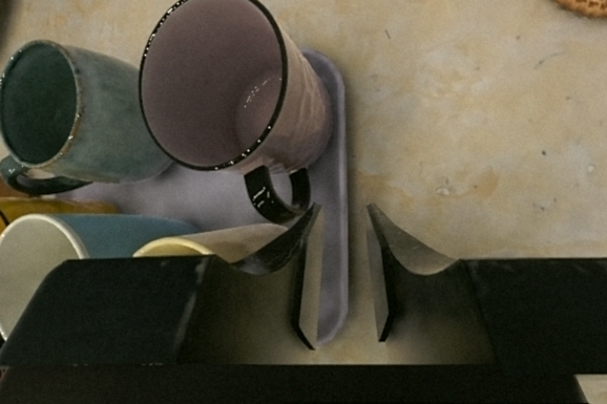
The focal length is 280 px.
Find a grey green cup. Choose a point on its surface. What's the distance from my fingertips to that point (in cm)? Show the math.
Where the fingertips would meet: at (343, 201), depth ≈ 14.2 cm
Grey green cup: at (40, 97), depth ≈ 20.9 cm
Forward = object depth - fingertip depth = 20.9 - 14.2 = 6.7 cm
Right of the fingertips ≈ -22.4 cm
Down from the fingertips ≈ -7.9 cm
Distance = √(forward² + right² + down²) = √(6.7² + (-22.4)² + (-7.9)²) = 24.7 cm
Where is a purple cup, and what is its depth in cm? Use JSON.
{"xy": [220, 91], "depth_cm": 20.1}
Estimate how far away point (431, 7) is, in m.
0.19
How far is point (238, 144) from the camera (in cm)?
22.0
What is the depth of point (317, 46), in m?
0.22
